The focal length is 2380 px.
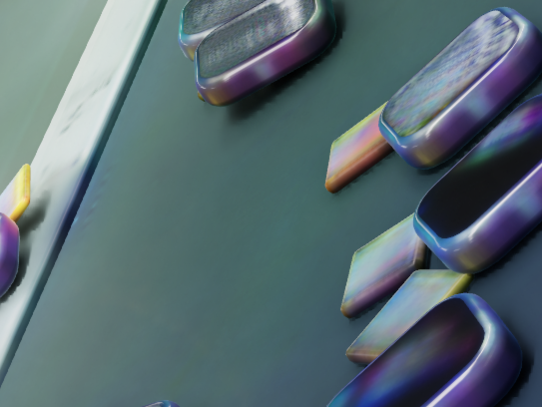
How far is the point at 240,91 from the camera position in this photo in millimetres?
775

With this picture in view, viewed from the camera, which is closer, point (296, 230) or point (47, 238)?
point (296, 230)

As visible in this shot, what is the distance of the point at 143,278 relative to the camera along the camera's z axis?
742mm

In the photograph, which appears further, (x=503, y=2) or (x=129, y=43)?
(x=129, y=43)

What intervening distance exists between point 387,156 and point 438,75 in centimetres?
3.1

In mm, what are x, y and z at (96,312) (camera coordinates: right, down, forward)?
(-55, 34, 750)

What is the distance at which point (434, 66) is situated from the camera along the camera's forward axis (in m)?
0.663

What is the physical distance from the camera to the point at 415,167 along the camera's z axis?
644mm

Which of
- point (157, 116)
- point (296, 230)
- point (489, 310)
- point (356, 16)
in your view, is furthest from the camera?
point (157, 116)

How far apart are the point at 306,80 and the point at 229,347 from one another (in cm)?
14.1

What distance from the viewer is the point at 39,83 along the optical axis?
3.292 feet

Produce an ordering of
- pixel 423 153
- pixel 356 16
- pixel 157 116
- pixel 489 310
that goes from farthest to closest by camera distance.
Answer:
pixel 157 116
pixel 356 16
pixel 423 153
pixel 489 310

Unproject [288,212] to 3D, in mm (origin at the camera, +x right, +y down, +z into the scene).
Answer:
(5, 3, 696)

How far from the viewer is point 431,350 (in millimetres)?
538

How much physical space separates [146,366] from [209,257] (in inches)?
1.77

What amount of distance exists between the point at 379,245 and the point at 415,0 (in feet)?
0.488

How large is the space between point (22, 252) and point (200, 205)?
10.5 centimetres

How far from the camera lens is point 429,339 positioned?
1.780 feet

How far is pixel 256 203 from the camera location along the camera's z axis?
721mm

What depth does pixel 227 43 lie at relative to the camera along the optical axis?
79.1cm

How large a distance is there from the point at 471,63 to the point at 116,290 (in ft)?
0.530

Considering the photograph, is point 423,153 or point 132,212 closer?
point 423,153

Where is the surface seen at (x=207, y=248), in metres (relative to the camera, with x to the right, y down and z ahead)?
(-0.019, 0.014, 0.722)
